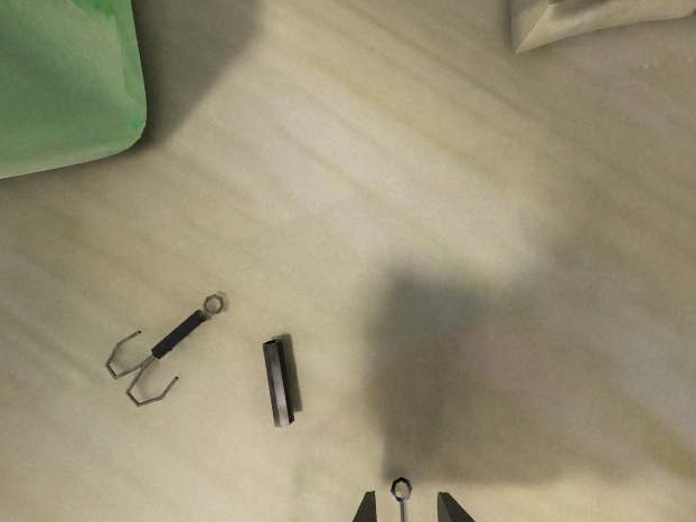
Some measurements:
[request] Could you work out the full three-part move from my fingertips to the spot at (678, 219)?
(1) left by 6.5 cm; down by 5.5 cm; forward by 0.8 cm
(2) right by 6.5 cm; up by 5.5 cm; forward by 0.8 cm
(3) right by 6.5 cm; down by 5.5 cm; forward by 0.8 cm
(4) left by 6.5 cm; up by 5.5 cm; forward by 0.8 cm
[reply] (2)
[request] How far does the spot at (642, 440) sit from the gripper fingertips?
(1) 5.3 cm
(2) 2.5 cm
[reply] (1)
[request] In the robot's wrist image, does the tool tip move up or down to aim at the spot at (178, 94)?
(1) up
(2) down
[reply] (1)
